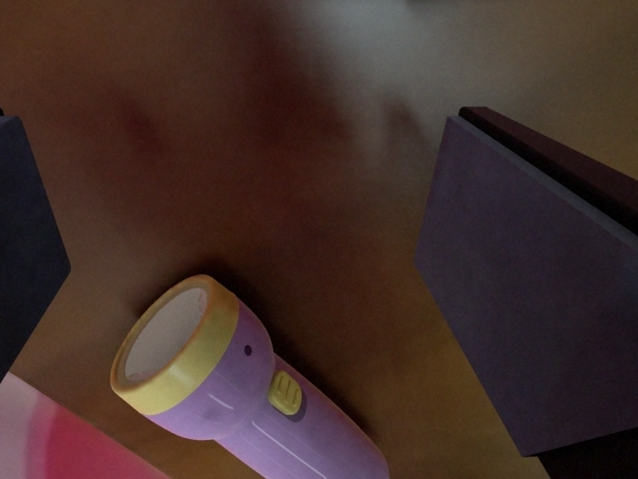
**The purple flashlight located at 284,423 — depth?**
13.1 cm

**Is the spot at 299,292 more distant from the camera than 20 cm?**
No

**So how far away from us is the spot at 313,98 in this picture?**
11.1 cm

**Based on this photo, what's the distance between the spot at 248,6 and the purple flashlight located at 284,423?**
12.2 cm

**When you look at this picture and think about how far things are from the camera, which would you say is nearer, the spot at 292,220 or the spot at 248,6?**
The spot at 248,6

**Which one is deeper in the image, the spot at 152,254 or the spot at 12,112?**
The spot at 152,254

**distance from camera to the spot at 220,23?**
10.0 cm

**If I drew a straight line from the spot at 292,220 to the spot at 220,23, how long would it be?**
5.9 cm

